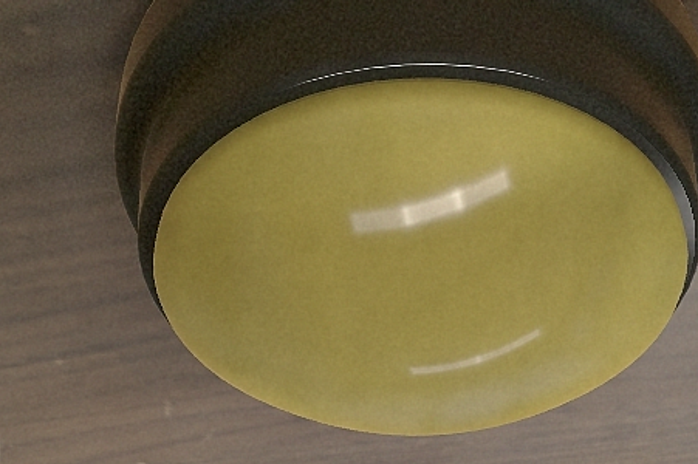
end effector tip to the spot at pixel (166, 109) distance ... 5.2 cm
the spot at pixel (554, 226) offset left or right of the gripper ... Right 2.0 cm
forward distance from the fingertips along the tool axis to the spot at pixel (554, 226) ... 2.5 cm
